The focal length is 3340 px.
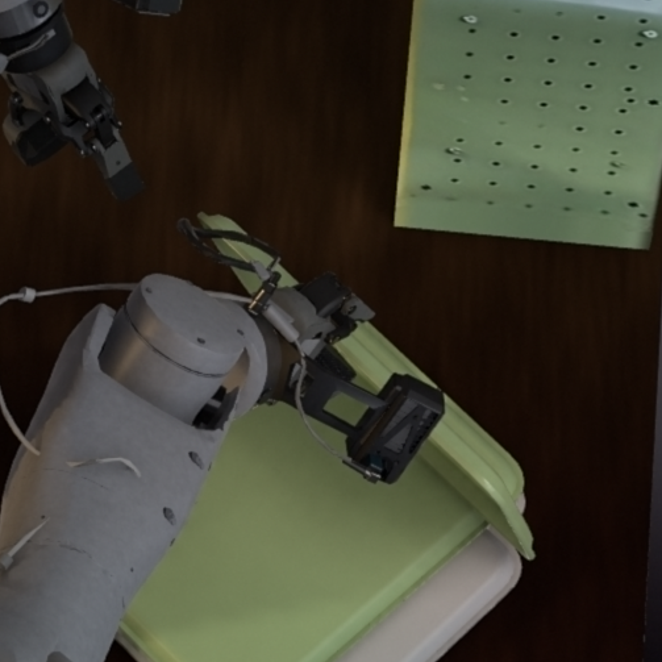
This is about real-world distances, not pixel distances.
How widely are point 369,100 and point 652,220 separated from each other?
257 millimetres

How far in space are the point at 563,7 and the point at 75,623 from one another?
674mm

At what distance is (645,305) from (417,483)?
25.5cm

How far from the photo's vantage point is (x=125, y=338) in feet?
6.63

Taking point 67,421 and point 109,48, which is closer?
point 67,421

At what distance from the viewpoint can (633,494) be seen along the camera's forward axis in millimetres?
2511

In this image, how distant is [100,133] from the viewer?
2.36 meters

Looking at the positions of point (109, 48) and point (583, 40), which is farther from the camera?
point (109, 48)

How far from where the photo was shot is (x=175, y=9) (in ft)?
7.89

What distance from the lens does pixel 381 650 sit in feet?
7.92

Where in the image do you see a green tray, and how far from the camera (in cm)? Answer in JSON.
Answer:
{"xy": [450, 461], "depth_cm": 244.9}

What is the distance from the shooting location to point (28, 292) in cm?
205.0

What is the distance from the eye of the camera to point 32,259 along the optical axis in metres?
2.59

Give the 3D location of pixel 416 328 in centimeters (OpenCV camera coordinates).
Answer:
(6.6, -0.2, 257.1)

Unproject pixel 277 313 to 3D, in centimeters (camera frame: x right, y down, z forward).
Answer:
(-3.4, -1.1, 211.0)

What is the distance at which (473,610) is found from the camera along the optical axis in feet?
8.00

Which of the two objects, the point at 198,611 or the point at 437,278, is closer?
the point at 198,611

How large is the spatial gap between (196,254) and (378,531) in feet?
0.96
